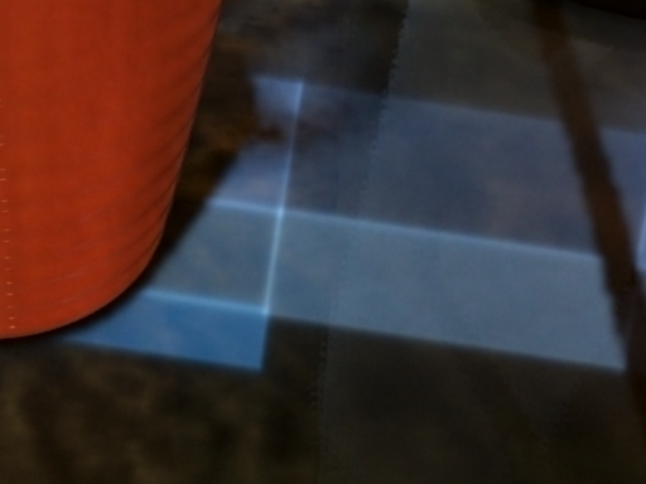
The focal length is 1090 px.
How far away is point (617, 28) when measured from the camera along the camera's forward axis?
27.2cm

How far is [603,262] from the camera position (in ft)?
0.69

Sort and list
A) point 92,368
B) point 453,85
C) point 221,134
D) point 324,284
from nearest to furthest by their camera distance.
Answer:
point 92,368 → point 324,284 → point 221,134 → point 453,85

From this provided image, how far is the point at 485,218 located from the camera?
0.21 metres

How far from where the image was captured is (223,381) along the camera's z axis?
17.6cm

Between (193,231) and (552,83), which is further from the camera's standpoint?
(552,83)

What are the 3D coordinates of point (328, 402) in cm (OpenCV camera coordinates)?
(0.1, 2.6, 17.6)

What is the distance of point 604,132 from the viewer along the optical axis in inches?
9.46

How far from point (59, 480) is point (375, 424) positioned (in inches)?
1.96

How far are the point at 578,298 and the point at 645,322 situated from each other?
0.01 meters

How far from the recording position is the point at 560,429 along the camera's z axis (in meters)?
0.18

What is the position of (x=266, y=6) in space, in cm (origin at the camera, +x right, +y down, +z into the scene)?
(-1.3, -5.6, 25.7)

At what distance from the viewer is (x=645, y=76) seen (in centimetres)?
25.9

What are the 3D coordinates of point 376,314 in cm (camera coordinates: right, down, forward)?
(0.9, 1.3, 19.2)

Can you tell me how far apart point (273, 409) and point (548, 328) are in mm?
53

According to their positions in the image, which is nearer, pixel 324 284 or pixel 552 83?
pixel 324 284

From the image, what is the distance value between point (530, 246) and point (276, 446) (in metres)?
0.07

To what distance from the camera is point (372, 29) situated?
0.26 m

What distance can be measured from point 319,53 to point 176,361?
96mm

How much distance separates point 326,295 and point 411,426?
0.03 meters

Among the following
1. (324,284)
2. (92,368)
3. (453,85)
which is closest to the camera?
(92,368)

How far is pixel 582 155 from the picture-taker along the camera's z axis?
0.23 metres

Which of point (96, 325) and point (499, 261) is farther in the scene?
point (499, 261)
